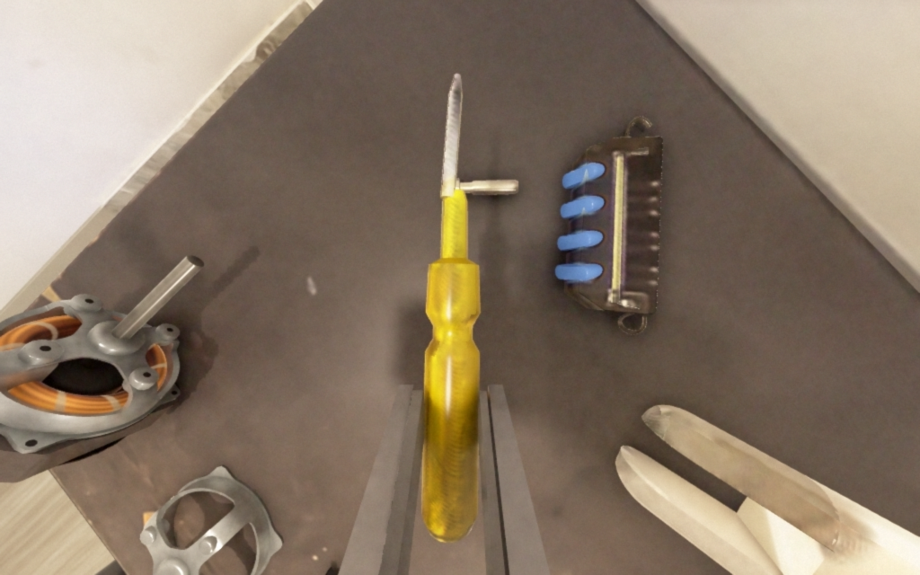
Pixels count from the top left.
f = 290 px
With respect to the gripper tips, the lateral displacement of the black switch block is 82 mm right.
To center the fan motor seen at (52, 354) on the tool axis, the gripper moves 174 mm left and 14 mm down.
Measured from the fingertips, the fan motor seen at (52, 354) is 179 mm away.
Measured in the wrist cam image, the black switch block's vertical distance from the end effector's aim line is 29 mm up.
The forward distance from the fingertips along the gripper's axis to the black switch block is 79 mm.
